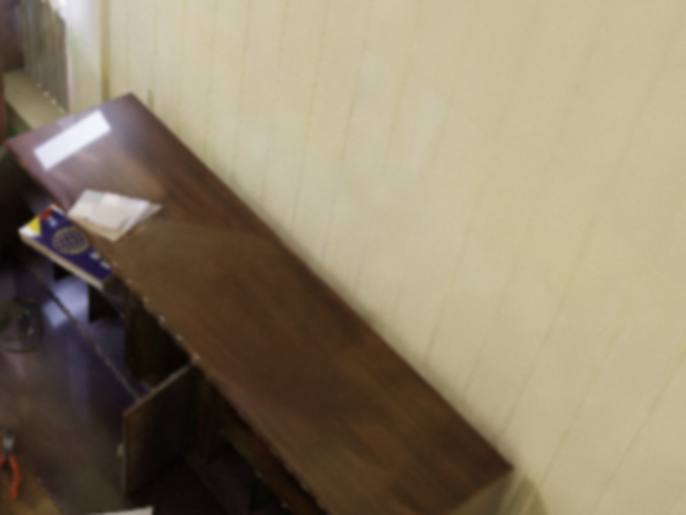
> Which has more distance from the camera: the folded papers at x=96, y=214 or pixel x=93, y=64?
Pixel x=93, y=64
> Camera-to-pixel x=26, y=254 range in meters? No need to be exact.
2.1 metres
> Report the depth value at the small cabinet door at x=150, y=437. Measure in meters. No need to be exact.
1.7 metres
